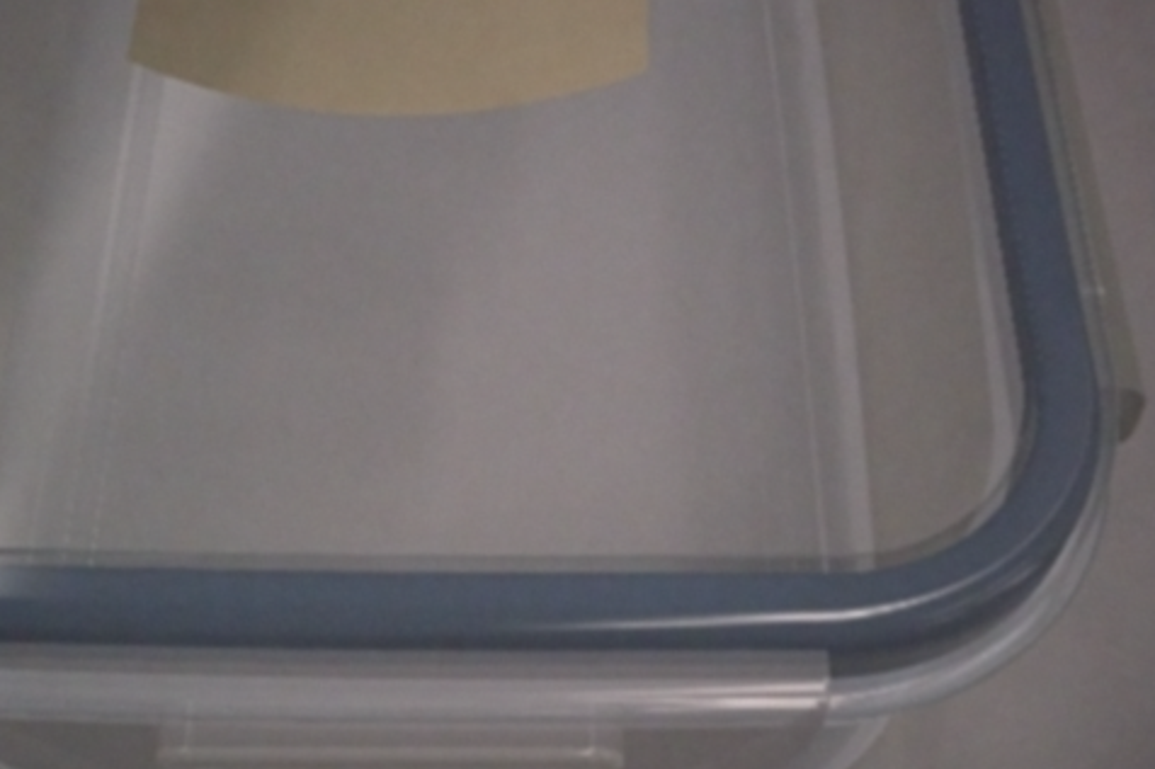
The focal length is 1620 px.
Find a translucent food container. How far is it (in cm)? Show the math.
Pixel: (464, 767)
Opposite edges: (155, 762), (623, 762)
Apparent size = 623 - 155 = 468 px
True size ≈ 2.8 cm
Distance from the camera = focal length · true size / apparent size = 1620 · 2.8 / 468 = 9.7 cm
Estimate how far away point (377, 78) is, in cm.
11.1
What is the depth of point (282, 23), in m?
0.113
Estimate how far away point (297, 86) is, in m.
0.110
